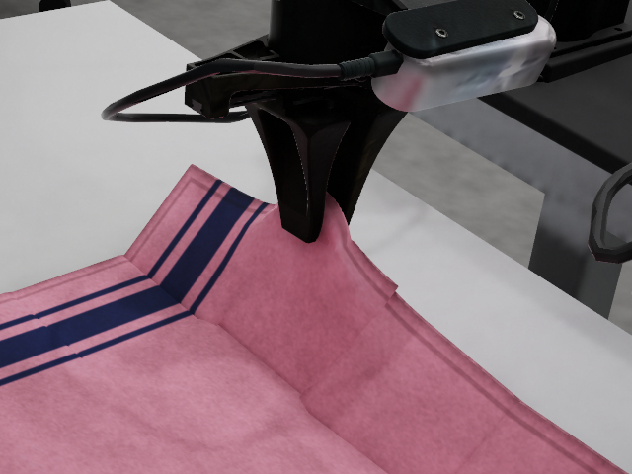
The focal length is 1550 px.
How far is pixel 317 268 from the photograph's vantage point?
0.73 metres

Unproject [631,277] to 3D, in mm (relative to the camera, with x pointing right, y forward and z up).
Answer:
(484, 2376, -63)

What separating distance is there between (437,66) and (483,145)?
1.028 ft

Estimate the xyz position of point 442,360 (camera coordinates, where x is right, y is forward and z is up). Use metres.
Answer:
(0.057, 0.697, -0.056)

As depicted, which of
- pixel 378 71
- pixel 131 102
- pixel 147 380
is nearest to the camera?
pixel 378 71

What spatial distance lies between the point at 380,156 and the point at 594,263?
68.54 inches

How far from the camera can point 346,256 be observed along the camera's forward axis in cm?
72.3

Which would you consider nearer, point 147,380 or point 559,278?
point 147,380

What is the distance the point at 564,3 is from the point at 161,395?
36.1 cm

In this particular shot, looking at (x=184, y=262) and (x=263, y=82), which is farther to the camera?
(x=184, y=262)

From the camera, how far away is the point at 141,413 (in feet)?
2.31

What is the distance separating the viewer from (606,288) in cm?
91.6

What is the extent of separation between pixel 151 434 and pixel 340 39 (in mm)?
194

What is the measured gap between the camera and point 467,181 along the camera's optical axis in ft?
8.49

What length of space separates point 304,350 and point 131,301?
102 mm

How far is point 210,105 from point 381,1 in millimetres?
85

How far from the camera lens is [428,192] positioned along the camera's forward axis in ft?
8.32

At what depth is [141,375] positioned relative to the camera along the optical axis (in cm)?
72.9

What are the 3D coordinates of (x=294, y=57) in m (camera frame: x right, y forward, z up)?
(-0.009, 0.672, 0.077)

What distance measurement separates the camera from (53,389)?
2.339ft

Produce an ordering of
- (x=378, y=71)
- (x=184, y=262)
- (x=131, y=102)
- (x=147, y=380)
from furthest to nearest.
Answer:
(x=184, y=262), (x=147, y=380), (x=131, y=102), (x=378, y=71)

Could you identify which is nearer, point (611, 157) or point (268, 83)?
point (268, 83)

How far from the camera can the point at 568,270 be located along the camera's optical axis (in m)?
0.90
